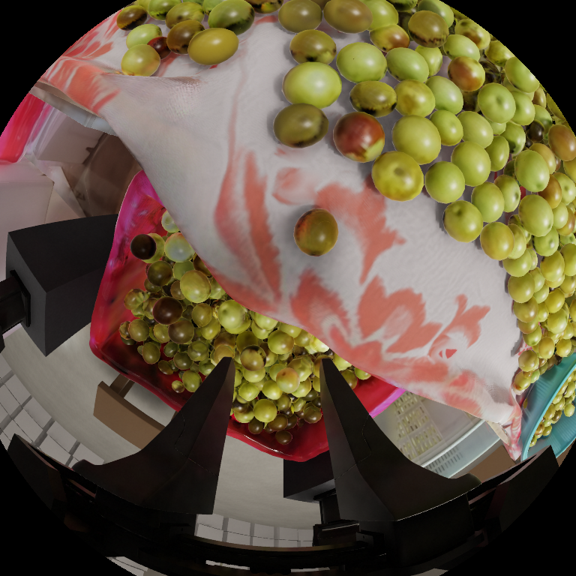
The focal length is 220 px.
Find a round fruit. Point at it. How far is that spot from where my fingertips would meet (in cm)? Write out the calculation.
Where the fingertips would meet: pixel (276, 364), depth: about 9.9 cm
Round fruit: pixel (307, 233), depth: about 11.8 cm
Ahead = object depth - fingertip depth = 11.8 - 9.9 = 1.9 cm
Right of the fingertips: about 1.6 cm
Down from the fingertips: about -6.5 cm
Distance = sqrt(ahead^2 + right^2 + down^2) = sqrt(1.9^2 + 1.6^2 + (-6.5)^2) = 7.0 cm
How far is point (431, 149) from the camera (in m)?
0.096
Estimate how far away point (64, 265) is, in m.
0.199
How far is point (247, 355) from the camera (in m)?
0.247
